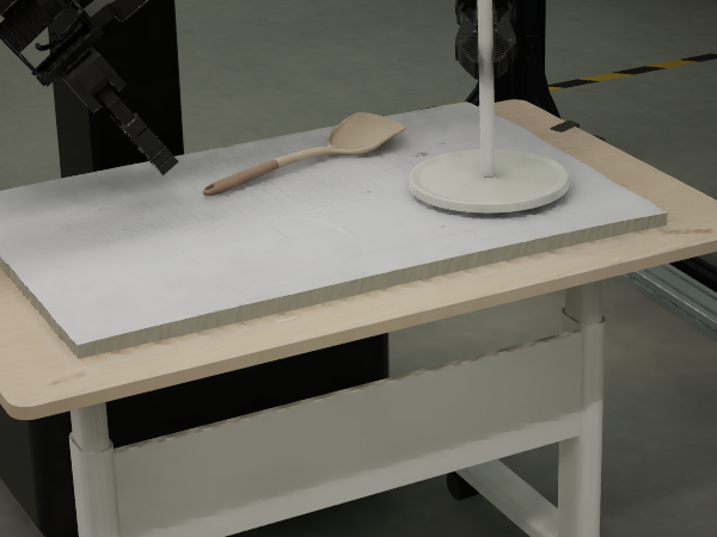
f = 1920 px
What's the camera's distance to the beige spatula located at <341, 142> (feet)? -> About 9 ft
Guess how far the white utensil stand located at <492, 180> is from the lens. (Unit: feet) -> About 8 ft
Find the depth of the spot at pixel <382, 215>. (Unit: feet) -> About 8 ft
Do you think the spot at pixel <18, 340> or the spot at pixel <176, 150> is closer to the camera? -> The spot at pixel <18, 340>
